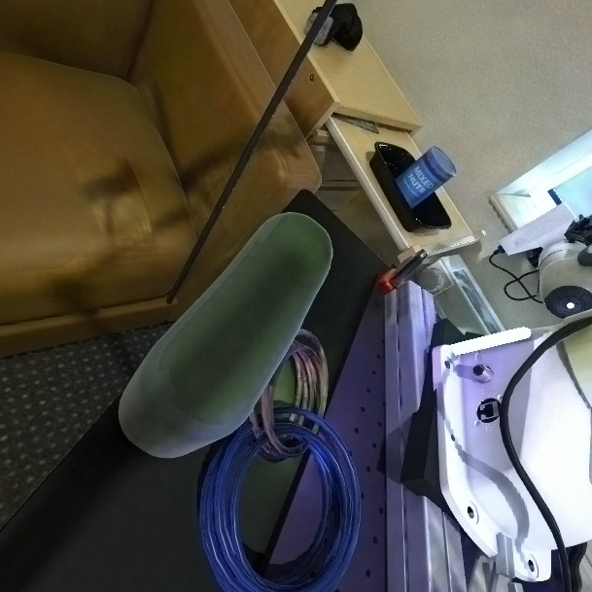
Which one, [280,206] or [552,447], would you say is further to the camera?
[280,206]

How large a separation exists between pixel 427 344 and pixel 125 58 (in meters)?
0.907

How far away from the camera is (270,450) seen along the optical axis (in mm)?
285

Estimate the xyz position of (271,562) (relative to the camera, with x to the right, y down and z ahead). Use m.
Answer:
(-0.017, 0.191, 0.272)

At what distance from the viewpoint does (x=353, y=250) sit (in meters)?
0.541

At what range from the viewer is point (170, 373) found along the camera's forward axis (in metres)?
0.183

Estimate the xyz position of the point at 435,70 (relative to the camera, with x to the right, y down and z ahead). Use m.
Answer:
(0.395, -0.641, 1.063)

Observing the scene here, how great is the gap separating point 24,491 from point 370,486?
31.43 inches

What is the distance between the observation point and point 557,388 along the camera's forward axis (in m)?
0.309

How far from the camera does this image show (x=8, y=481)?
0.777m

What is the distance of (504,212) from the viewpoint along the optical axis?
0.989 m

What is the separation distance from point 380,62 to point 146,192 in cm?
79.1

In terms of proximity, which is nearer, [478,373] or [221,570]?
[221,570]

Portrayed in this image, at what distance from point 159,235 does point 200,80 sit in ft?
1.005

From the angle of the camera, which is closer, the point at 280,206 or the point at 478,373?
the point at 478,373

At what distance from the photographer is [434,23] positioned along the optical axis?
104.6 cm

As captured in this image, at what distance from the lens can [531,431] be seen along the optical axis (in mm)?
300
